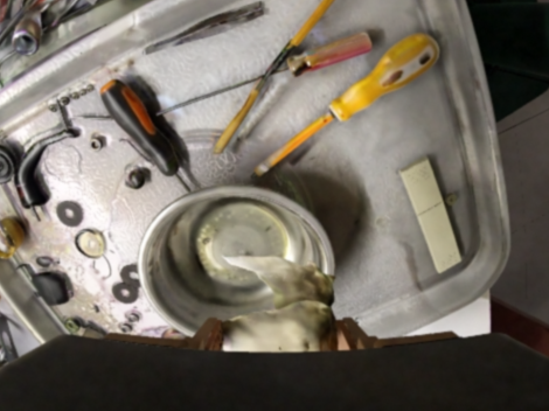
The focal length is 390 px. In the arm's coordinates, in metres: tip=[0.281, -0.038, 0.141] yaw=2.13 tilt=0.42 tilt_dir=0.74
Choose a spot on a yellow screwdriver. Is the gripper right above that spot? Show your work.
Yellow screwdriver: at (405, 62)
Spot straight below the gripper: (264, 210)
Error right in the image ≈ 0.094 m
Error up in the image ≈ 0.109 m
Image right, in the arm's axes = (cos(yaw), sin(yaw)) = (cos(2.13), sin(2.13)) = (-0.531, 0.848)
Image up, in the arm's axes = (-sin(yaw), cos(yaw)) = (-0.848, -0.531)
Move = error right × image right + error up × image up = 0.094 × (-0.531, 0.848) + 0.109 × (-0.848, -0.531) = (-0.142, 0.022) m
Target = tip + move = (0.281, -0.038) + (-0.142, 0.022) = (0.139, -0.016) m
Length of the move = √((-0.142)² + 0.022²) = 0.144 m
Lined up (within 0.02 m)? 0.144 ≥ 0.02, so no
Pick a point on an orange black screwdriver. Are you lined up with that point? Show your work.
Orange black screwdriver: at (161, 153)
Spot straight below the gripper: (264, 210)
Error right in the image ≈ -0.071 m
Error up in the image ≈ 0.045 m
Image right, in the arm's axes = (cos(yaw), sin(yaw)) = (cos(2.13), sin(2.13)) = (-0.531, 0.848)
Image up, in the arm's axes = (-sin(yaw), cos(yaw)) = (-0.848, -0.531)
Move = error right × image right + error up × image up = -0.071 × (-0.531, 0.848) + 0.045 × (-0.848, -0.531) = (0.000, -0.084) m
Target = tip + move = (0.281, -0.038) + (0.000, -0.084) = (0.281, -0.122) m
Length of the move = √(0.000² + (-0.084)²) = 0.084 m
Lined up (within 0.02 m)? 0.084 ≥ 0.02, so no
